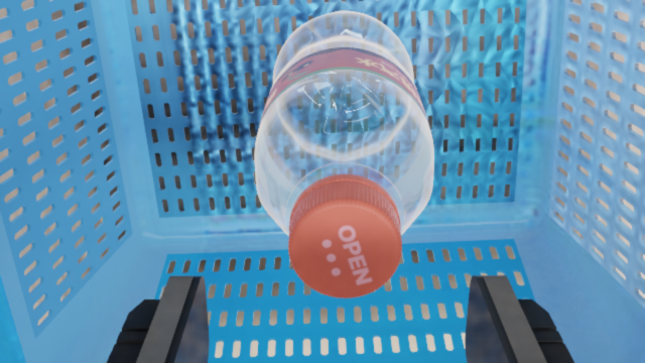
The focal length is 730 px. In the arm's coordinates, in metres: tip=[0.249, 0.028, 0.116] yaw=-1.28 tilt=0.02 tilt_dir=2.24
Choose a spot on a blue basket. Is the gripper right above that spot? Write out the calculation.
Blue basket: pixel (603, 316)
Spot straight below the gripper: (337, 261)
Offset right in the image: about 0.111 m
Offset up in the image: about -0.083 m
Image right, in the arm's axes = (cos(yaw), sin(yaw)) = (cos(-1.28), sin(-1.28)) = (0.287, -0.958)
Image up, in the arm's axes = (-sin(yaw), cos(yaw)) = (0.958, 0.287)
Move = offset right * image right + offset up * image up = 0.111 * (0.287, -0.958) + (-0.083) * (0.958, 0.287) = (-0.048, -0.130) m
Target = tip + move = (0.249, 0.028) + (-0.048, -0.130) = (0.201, -0.102) m
Length of the move = sqrt((-0.048)^2 + (-0.130)^2) = 0.139 m
Lined up (within 0.02 m)? 0.139 >= 0.02, so no
